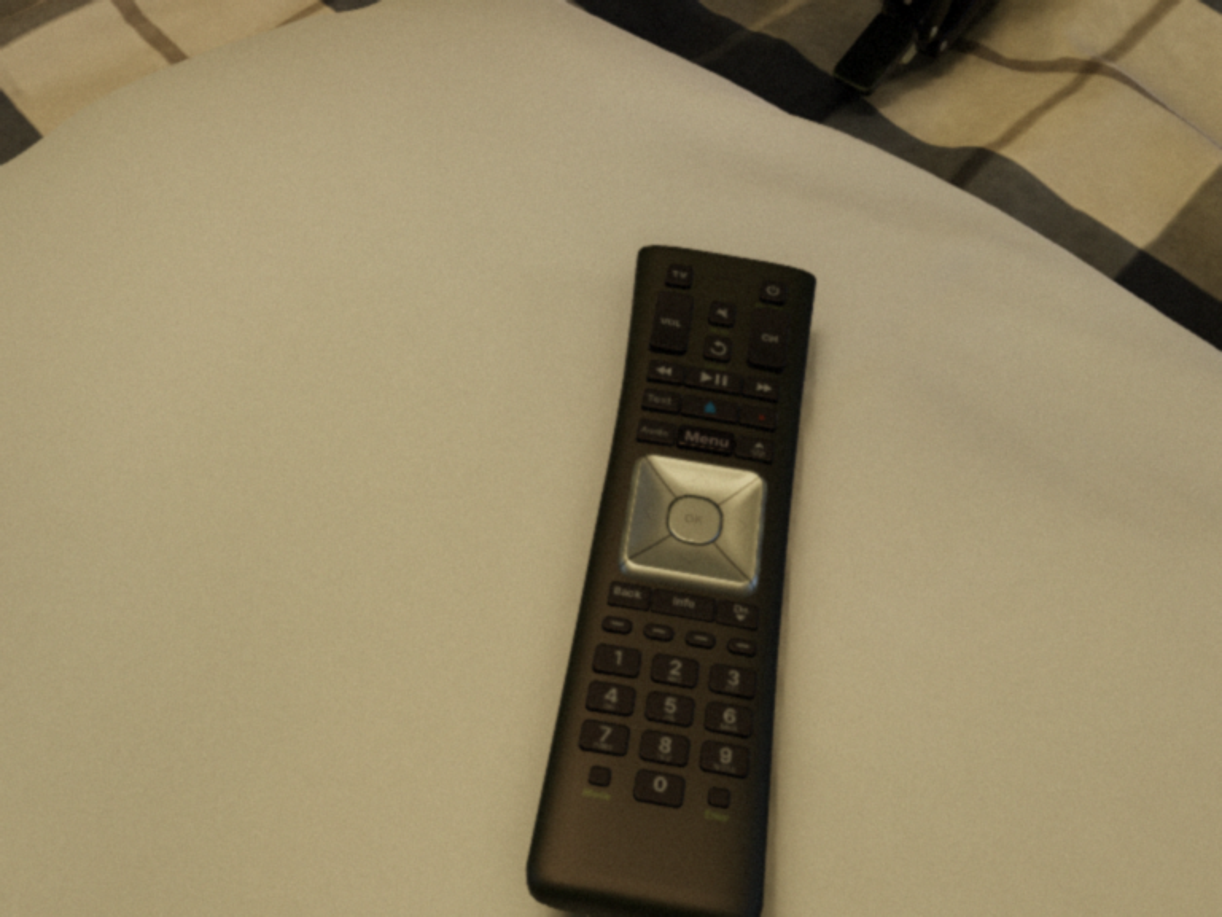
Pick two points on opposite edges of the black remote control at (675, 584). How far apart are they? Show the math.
True size: about 4.7 cm
Opposite edges: (585, 577), (782, 594)
Apparent size = sqrt((782 - 585)^2 + (594 - 577)^2) = 198 px
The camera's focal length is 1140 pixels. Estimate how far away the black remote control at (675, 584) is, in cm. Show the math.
Distance from the camera = focal length * true size / apparent size = 1140 * 4.7 / 198 = 27.1 cm
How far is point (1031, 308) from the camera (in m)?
0.375
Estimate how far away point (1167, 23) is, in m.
0.543
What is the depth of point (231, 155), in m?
0.394
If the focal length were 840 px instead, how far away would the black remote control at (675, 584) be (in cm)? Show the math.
Distance from the camera = focal length * true size / apparent size = 840 * 4.7 / 198 = 19.9 cm
